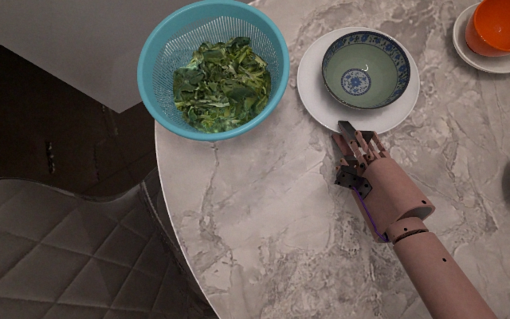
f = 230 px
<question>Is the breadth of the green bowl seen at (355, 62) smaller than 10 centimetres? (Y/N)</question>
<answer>N</answer>
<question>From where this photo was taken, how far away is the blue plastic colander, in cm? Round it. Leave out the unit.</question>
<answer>42</answer>
